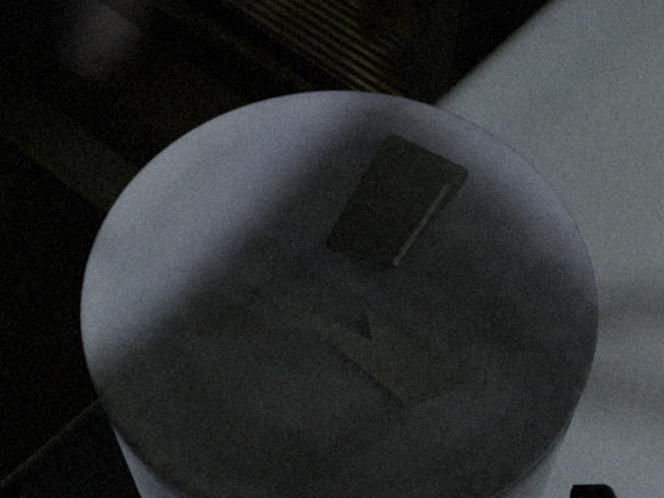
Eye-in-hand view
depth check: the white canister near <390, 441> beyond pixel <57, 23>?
No.
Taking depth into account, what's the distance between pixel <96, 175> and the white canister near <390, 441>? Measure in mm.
1316 mm.
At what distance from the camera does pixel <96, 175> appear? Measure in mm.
1456 mm.
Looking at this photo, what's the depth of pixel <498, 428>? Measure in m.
0.181 m.
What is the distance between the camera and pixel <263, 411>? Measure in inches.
7.2 in.
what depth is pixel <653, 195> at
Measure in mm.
373 mm.
